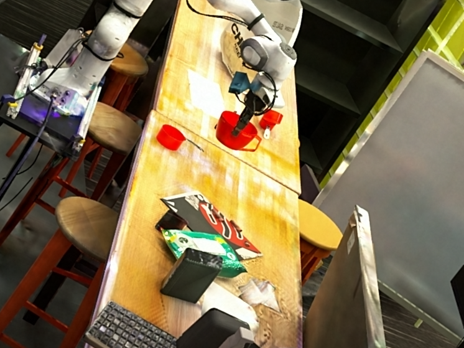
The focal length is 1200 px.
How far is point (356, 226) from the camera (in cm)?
323.8
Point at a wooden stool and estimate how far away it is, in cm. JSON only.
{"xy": [99, 225], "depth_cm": 394.4}
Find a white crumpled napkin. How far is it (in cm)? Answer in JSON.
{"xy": [258, 296], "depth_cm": 343.4}
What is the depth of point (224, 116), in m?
4.039
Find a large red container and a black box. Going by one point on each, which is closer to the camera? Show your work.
Large red container: at (237, 144), depth ~ 395.8 cm
Black box: at (186, 286), depth ~ 316.9 cm
Depths: 316.9 < 395.8
Closer: black box
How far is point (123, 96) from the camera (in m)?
5.460
